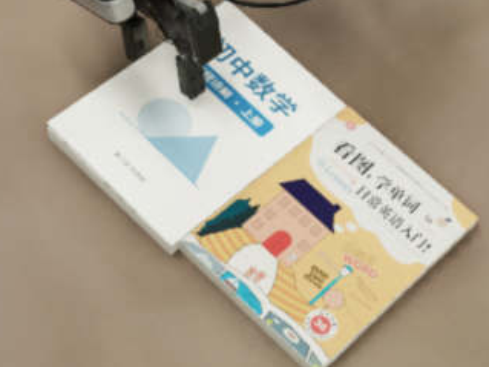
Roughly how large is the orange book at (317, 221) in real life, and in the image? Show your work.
Physical size ≈ 17.5 cm
Edge pixels: (268, 169), (394, 302)
Apparent size = √((394 - 268)² + (302 - 169)²) = 183 px
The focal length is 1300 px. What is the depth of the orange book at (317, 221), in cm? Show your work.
Distance from the camera = focal length · physical size / apparent size = 1300 · 17.5 / 183 = 124.3 cm
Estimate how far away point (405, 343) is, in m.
1.176
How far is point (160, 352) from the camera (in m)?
1.125
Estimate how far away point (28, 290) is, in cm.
113.6
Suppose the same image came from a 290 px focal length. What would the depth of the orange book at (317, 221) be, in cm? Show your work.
Distance from the camera = focal length · physical size / apparent size = 290 · 17.5 / 183 = 27.7 cm
